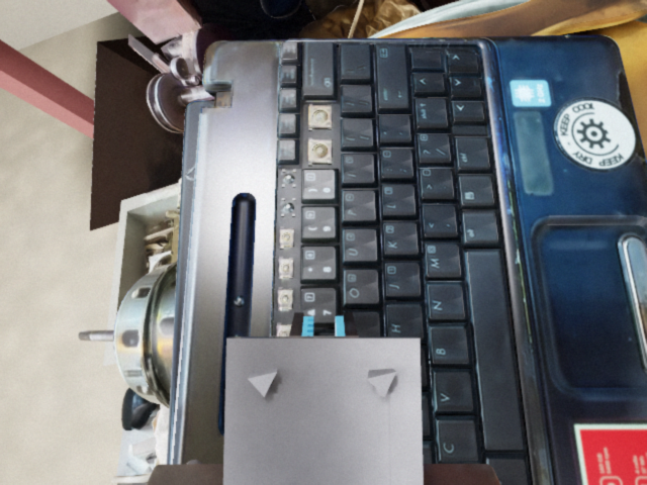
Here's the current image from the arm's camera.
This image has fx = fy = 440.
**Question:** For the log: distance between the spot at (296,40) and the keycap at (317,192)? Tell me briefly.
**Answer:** ~3.5 in

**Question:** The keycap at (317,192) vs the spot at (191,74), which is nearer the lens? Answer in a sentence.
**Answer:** That's the keycap at (317,192).

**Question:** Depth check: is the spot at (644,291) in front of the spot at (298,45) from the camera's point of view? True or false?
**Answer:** True

